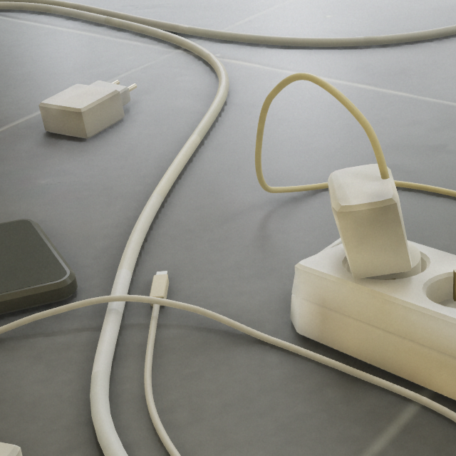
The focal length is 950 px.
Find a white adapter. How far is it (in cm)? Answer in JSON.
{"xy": [382, 229], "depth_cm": 42.4}
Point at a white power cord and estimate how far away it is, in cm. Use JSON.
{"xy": [76, 8], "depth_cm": 101.9}
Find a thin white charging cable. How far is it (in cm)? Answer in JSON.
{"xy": [384, 382], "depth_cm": 43.1}
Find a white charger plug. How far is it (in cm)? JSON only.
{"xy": [87, 105], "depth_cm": 70.9}
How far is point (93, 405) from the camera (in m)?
0.43
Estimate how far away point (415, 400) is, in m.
0.42
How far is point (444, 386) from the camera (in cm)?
42.2
